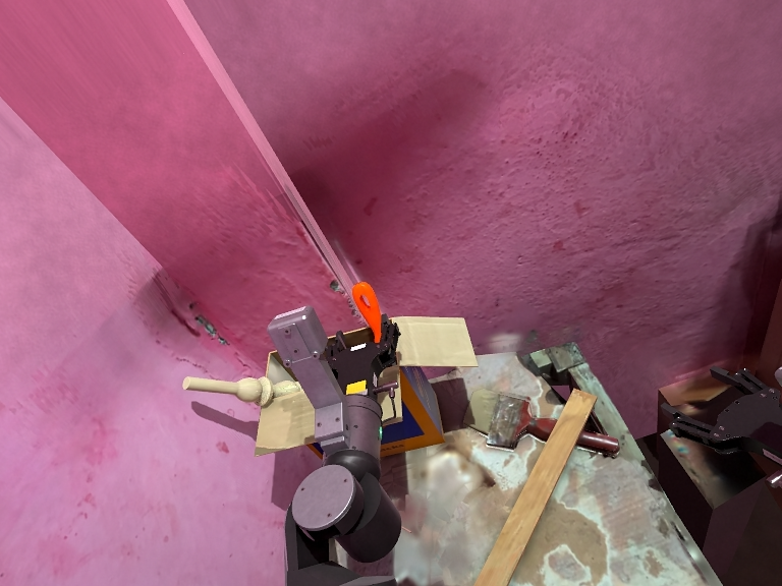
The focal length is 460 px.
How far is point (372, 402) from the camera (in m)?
0.496
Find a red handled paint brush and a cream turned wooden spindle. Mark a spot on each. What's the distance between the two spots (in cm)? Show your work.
Red handled paint brush: pixel (508, 417), depth ≈ 76.1 cm
Cream turned wooden spindle: pixel (249, 386), depth ≈ 64.9 cm
Offset in the image plane ≈ 40.1 cm
Depth offset = 76.1 - 64.9 = 11.2 cm
Distance = sqrt(offset in the image plane^2 + depth offset^2) = sqrt(40.1^2 + 11.2^2) = 41.6 cm
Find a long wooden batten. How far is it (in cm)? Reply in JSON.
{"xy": [518, 534], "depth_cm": 63.5}
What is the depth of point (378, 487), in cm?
41.0
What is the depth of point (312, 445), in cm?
77.4
